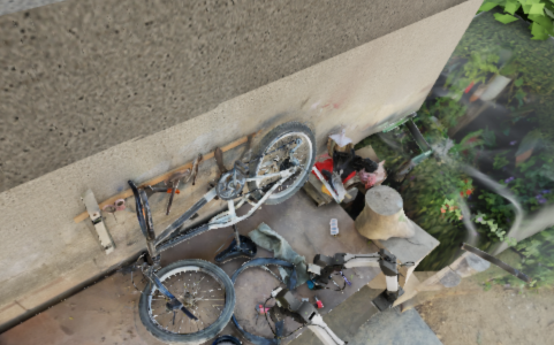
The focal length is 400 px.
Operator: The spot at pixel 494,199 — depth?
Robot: 3.15 m
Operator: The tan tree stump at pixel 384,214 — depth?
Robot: 2.25 m
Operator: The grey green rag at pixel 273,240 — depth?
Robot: 2.38 m
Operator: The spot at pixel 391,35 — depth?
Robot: 2.31 m
